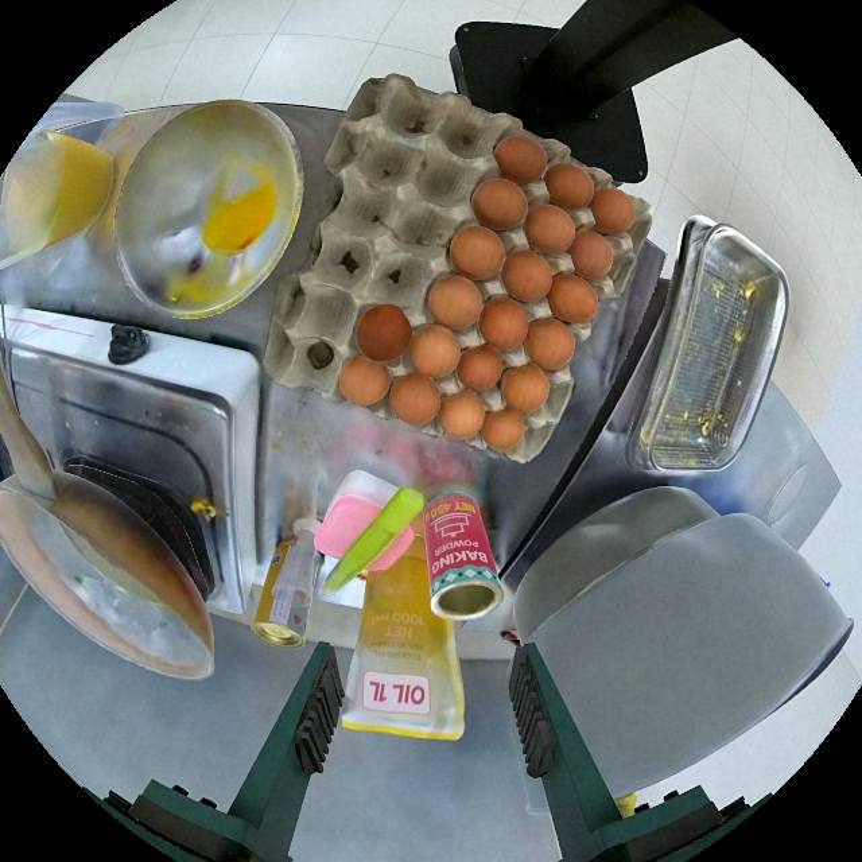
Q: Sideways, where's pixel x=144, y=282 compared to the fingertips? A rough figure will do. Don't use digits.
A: left twenty-five centimetres
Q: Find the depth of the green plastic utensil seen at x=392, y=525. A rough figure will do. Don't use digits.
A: thirty-three centimetres
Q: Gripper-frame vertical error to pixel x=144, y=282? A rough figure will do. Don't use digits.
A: up twenty-one centimetres
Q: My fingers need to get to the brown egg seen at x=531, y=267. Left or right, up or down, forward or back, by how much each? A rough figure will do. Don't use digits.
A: right eight centimetres / up twenty centimetres / forward seventeen centimetres
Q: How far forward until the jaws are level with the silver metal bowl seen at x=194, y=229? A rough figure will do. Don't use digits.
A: seventeen centimetres
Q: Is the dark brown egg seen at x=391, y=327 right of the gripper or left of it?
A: left
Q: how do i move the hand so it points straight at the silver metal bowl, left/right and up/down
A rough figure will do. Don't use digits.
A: left twenty-three centimetres / up twenty-seven centimetres
